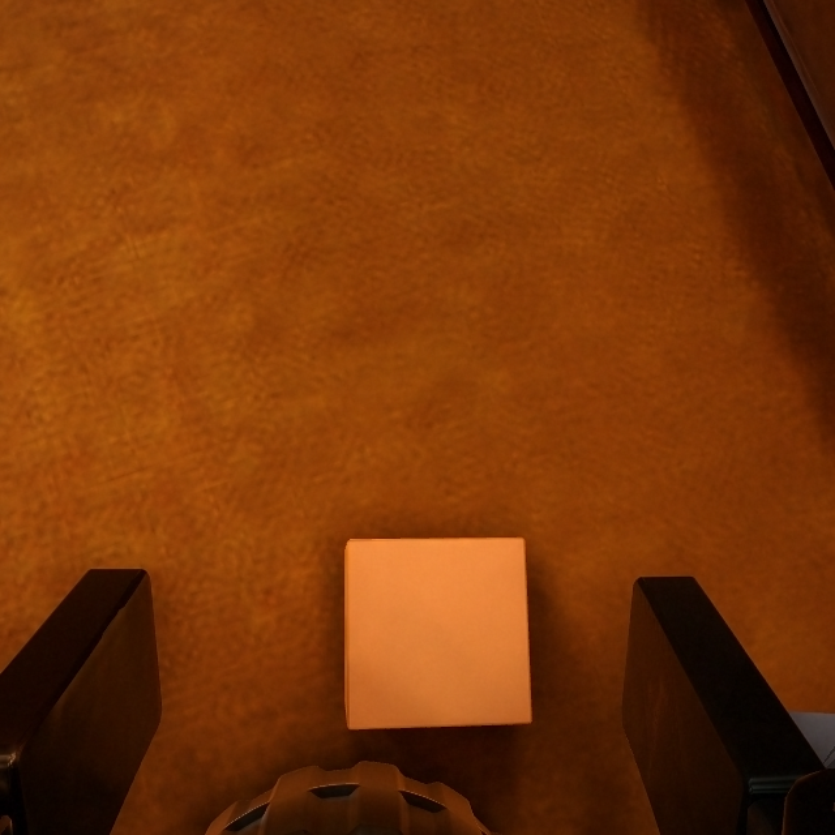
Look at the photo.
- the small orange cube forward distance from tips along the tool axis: 0.005 m
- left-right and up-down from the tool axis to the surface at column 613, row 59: right: 0.041 m, up: 0.079 m
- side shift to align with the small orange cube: right: 0.004 m
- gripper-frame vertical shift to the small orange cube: down: 0.005 m
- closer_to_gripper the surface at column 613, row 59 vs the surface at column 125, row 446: the surface at column 125, row 446
